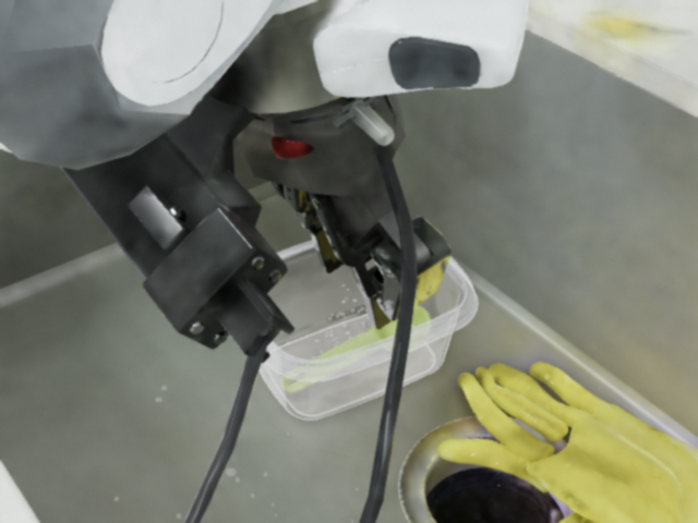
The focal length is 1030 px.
Say the depth of the yellow glove at (624, 461). (in centimetres) Roughly is fine. Write numbers in words. Sixty-three centimetres.
Give me the depth of the spot at pixel (458, 105). (in centimetres) Roughly is fine. Write numbers in words. Seventy-three centimetres.
What is the depth value of the spot at pixel (196, 136) in centimetres? Roughly is fine. Write numbers in words. Thirty-seven centimetres.
What is the distance between the camera and the spot at pixel (370, 118) in centimetres? Roughly is fine. Write numbers in words. Thirty-eight centimetres.
How far off is the spot at pixel (195, 180) from whoever took this picture in centimetres? Roughly is fine. Write numbers in words. Thirty-five centimetres.
What is the distance between the camera and the spot at pixel (14, 172) in centimetres? Roughly is fine. Write numbers in words. Seventy-three centimetres.
what's the real distance the spot at pixel (458, 105) to the yellow glove at (624, 461)
(in centimetres) Roughly is fine. Write numbers in words. Twenty-seven centimetres.
I want to know how far the spot at pixel (611, 39) is from the camera. (in centimetres) Roughly is fine. Write numbers in words. Sixty centimetres.
